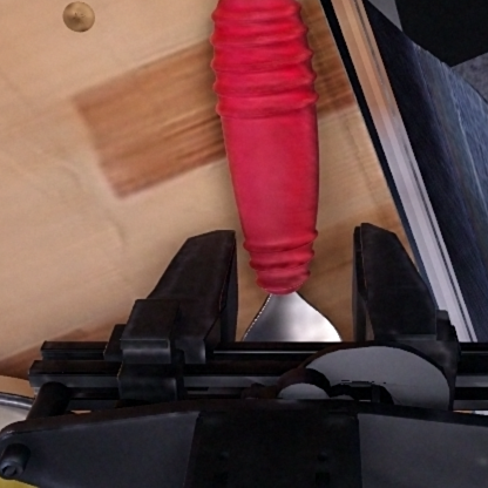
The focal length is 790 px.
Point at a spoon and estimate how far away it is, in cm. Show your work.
Pixel: (270, 97)
Endpoints: (227, 158), (318, 149)
Size in the image = √((318 − 227)² + (158 − 149)²) = 91 px
True size ≈ 2.2 cm
Depth = focal length × true size ÷ size in the image = 790 × 2.2 ÷ 91 = 19.1 cm
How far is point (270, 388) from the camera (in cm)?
14.3
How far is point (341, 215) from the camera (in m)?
0.212
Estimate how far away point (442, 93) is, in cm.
20.6
